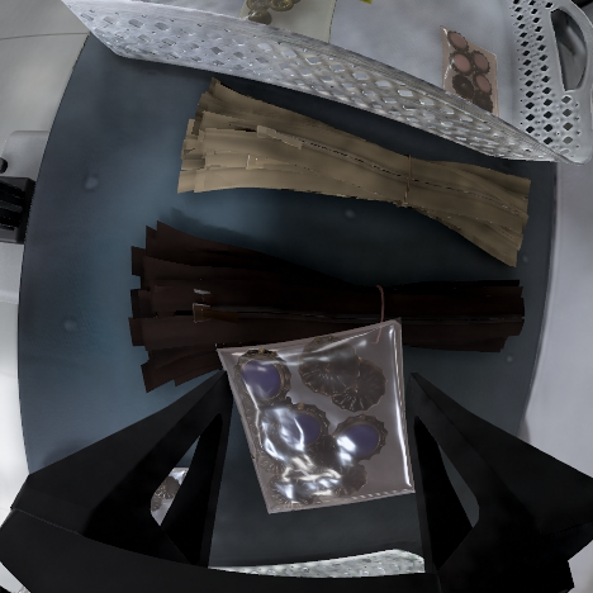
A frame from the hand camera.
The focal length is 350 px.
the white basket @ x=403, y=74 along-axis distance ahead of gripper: 7 cm.
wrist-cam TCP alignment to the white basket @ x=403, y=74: 3 cm right; 11 cm up.
